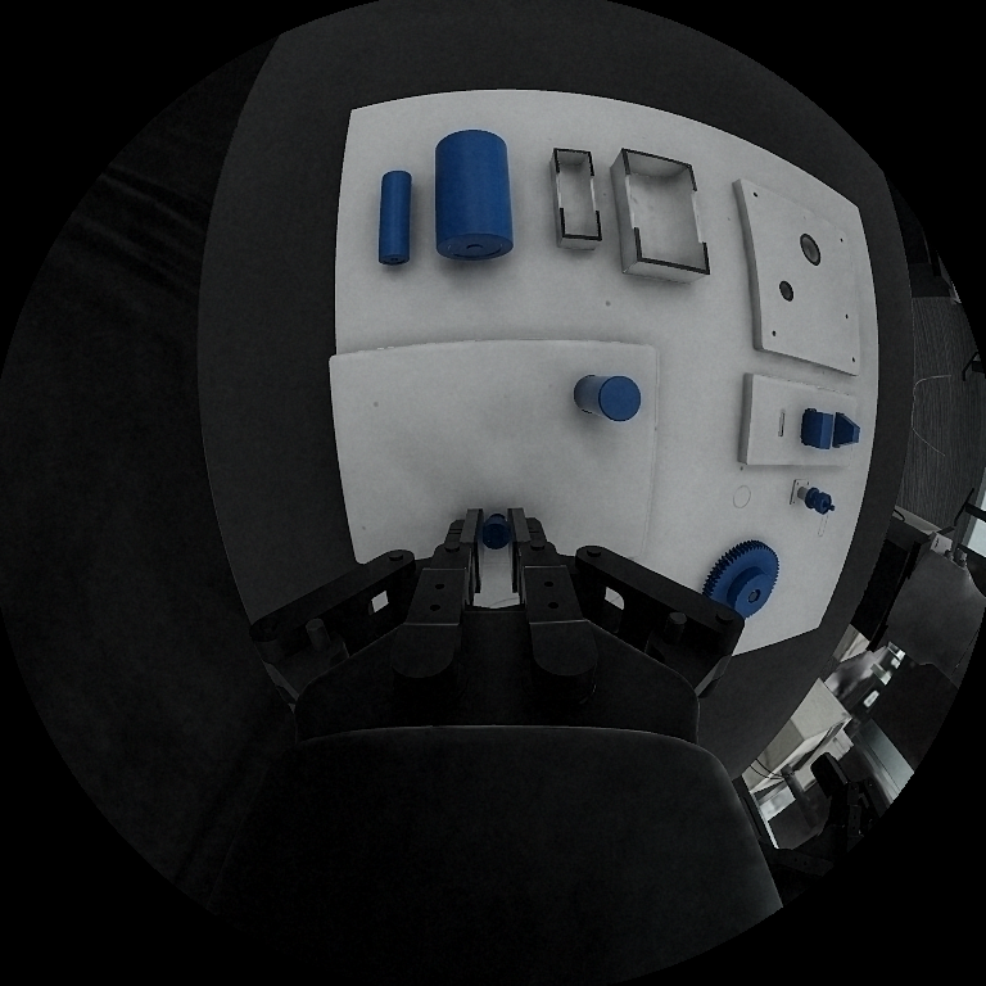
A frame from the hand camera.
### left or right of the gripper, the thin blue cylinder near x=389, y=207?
left

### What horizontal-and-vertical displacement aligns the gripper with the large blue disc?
157 mm right and 37 mm down

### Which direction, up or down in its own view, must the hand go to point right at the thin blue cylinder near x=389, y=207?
up

